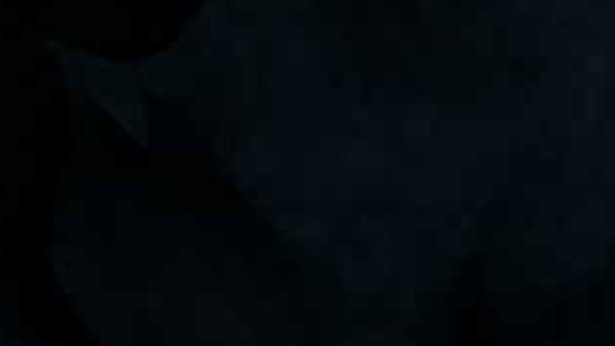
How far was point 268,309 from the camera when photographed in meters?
0.087

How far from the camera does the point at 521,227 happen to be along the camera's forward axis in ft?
0.255

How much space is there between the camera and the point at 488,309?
0.090 m

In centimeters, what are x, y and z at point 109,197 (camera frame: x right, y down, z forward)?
(-2.6, 0.5, 8.0)

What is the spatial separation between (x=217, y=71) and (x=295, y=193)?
1.8 centimetres

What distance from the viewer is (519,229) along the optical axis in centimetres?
7.8

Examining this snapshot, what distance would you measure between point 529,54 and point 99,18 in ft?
0.171

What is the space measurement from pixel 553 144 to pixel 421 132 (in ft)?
0.069

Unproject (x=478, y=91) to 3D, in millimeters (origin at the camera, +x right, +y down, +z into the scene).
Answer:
(23, -10, 61)

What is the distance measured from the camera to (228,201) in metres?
0.083

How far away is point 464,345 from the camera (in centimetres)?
9.2

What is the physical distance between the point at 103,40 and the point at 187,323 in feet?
0.136

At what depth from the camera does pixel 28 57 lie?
0.108m

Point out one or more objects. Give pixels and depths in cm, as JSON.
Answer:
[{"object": "dark navy cloth", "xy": [521, 270], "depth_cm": 8.2}]

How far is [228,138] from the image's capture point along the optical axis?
73 mm
